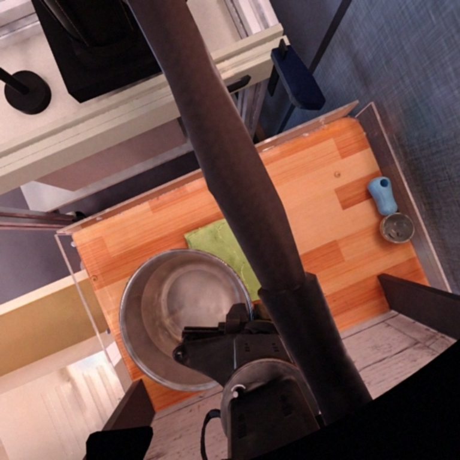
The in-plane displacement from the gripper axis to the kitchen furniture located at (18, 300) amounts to 0.35 metres to the left and 0.03 metres down.
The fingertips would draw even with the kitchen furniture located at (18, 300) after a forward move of 0.16 metres.
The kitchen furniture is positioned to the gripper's left.
